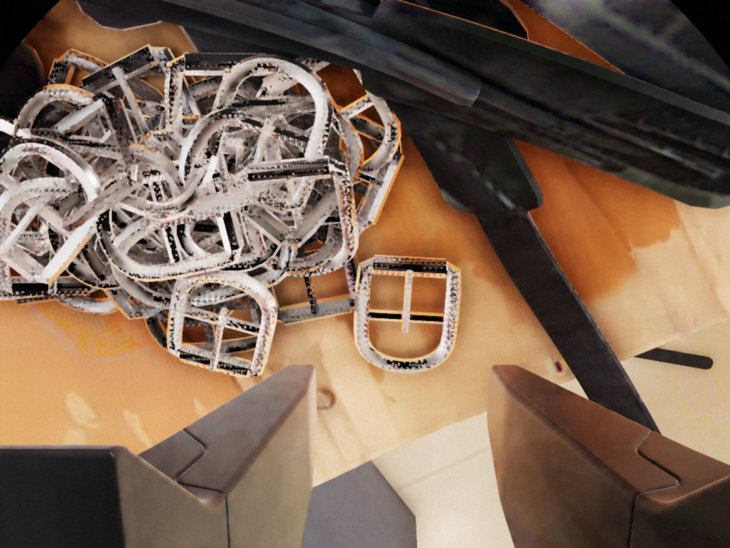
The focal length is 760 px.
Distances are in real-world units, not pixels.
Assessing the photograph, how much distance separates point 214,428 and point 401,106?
0.061 m

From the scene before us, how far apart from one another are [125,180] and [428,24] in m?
0.053

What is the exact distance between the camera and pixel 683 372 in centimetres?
56.5

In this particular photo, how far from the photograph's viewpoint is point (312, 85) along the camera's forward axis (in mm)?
118

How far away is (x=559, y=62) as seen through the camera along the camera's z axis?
0.105 metres

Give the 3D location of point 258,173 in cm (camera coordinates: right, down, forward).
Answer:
(-1.7, -1.6, 12.0)

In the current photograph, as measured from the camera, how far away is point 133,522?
4.9 cm

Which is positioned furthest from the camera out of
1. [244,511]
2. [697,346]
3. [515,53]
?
[697,346]

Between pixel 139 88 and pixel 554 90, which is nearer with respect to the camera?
pixel 554 90

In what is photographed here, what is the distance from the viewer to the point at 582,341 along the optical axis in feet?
0.445

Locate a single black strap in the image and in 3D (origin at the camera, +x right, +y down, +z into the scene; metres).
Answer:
(654, 354), at (0.211, 0.059, 0.558)

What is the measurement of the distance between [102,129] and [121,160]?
0.011m

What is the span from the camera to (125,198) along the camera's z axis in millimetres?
125

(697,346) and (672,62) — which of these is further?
(697,346)

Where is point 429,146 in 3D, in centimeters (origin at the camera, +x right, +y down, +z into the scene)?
(1.0, -2.1, 12.4)

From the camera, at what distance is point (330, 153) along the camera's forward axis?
0.421ft

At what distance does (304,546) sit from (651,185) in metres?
0.352

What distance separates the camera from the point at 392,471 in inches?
23.51
